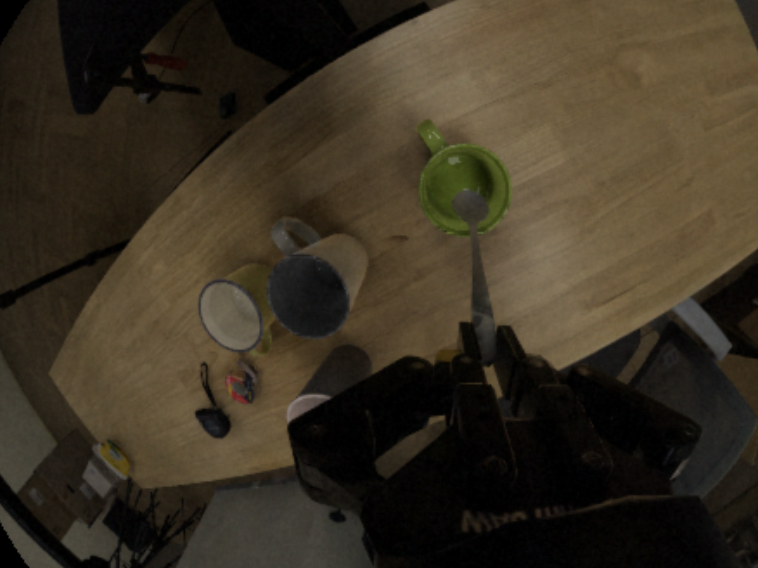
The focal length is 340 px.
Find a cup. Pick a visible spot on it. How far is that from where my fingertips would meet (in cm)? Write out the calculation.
Where the fingertips would meet: pixel (482, 341), depth ≈ 16.9 cm
Cup: pixel (310, 291), depth ≈ 37.1 cm
Ahead = object depth - fingertip depth = 37.1 - 16.9 = 20.2 cm
Right of the fingertips ≈ -16.1 cm
Down from the fingertips ≈ -2.1 cm
Total distance = √(ahead² + right² + down²) = √(20.2² + (-16.1)² + (-2.1)²) = 25.9 cm
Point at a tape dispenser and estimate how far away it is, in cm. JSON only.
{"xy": [251, 373], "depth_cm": 46.1}
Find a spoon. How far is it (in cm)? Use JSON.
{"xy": [466, 201], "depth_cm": 26.0}
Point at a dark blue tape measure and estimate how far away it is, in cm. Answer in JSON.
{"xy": [210, 418], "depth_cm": 48.8}
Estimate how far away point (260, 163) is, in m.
0.373
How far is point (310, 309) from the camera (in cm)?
34.9
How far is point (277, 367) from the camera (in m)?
0.476
